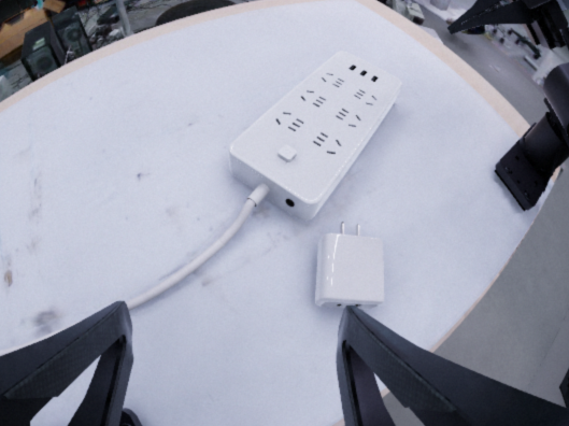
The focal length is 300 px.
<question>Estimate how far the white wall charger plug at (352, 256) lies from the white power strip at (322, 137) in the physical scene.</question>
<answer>10.6 centimetres</answer>
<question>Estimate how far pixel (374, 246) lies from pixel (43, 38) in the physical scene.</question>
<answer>164.5 centimetres</answer>
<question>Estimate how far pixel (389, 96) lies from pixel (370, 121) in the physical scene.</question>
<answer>5.4 centimetres</answer>
